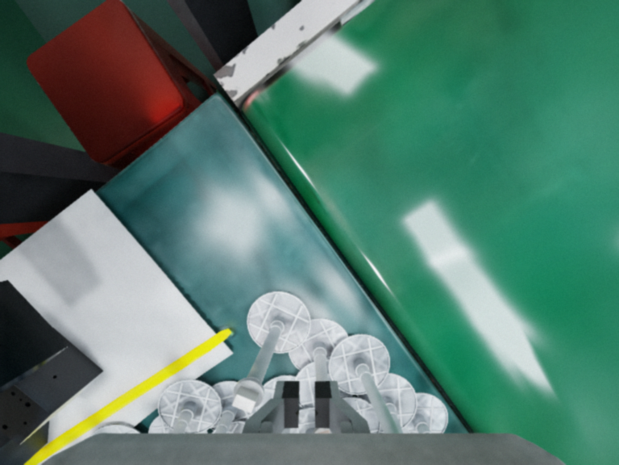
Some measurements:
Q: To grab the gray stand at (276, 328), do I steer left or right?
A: left
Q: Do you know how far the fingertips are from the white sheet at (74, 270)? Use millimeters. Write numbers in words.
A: three hundred eighty-seven millimetres
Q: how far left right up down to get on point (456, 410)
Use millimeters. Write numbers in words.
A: two hundred forty-two millimetres right; one hundred ninety-six millimetres down
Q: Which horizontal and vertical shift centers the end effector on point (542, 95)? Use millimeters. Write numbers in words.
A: two hundred ninety-five millimetres right; two hundred seventy millimetres up
